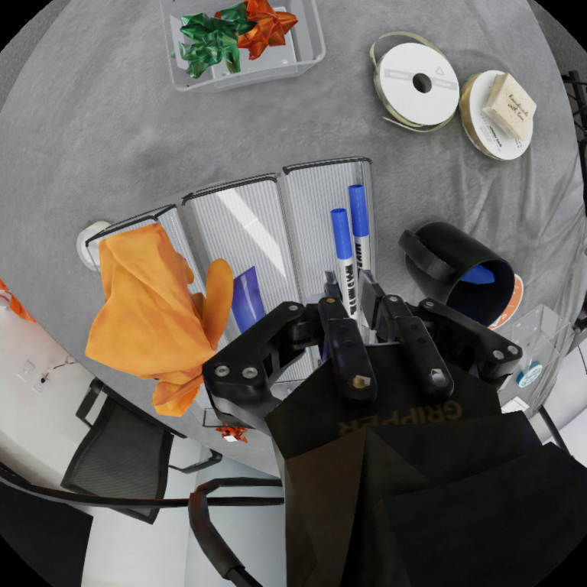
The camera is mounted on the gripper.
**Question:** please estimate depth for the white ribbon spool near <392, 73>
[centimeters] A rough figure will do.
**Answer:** 16

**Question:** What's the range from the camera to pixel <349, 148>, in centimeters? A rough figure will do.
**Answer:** 21

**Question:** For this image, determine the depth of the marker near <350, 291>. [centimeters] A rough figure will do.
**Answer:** 27

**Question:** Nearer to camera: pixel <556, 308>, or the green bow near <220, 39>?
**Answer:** green bow near <220, 39>

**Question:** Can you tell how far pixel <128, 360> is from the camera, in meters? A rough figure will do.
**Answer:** 0.16

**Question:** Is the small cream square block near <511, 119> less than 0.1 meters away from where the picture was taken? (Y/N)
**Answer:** N

